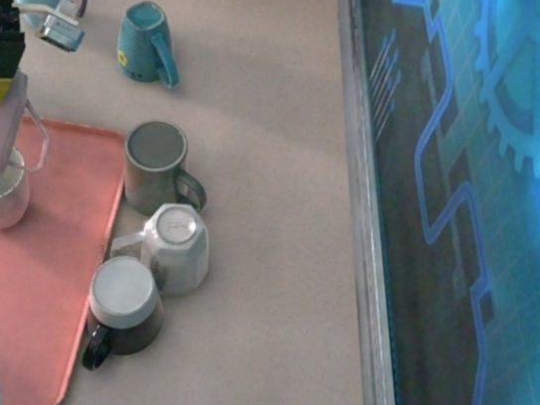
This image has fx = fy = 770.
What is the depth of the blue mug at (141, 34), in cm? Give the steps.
Real size ≈ 11.9 cm
Endpoints: (136, 4), (150, 82)
Size in pixels = √((150 − 136)² + (82 − 4)²) = 79 px
Depth = focal length × real size / size in pixels = 770 × 11.9 / 79 = 116.0 cm
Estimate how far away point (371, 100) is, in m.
1.17
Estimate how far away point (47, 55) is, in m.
1.13
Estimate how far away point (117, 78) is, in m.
1.12
